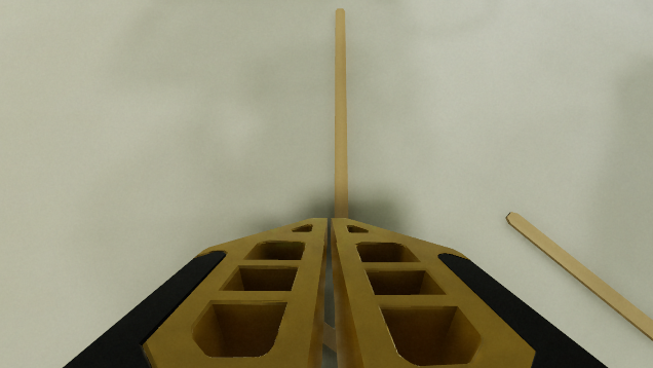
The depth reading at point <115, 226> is 10.8 centimetres.
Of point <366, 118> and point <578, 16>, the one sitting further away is point <578, 16>.
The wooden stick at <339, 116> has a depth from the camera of 12.4 centimetres.
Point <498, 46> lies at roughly 14.1 centimetres from the camera.
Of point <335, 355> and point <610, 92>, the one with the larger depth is point <610, 92>.
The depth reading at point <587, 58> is 13.7 centimetres.
